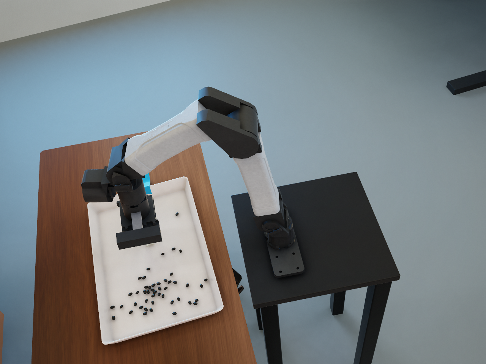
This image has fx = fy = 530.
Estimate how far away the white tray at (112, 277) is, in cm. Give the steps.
True size ≈ 26.5 cm
Edges: (94, 274), (206, 243)
Apparent size = √((206 − 94)² + (274 − 243)²) = 116 px
Depth = focal length × true size ÷ apparent size = 530 × 26.5 ÷ 116 = 121.1 cm
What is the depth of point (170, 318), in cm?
114.8
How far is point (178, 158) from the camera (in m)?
1.46
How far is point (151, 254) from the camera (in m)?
1.26
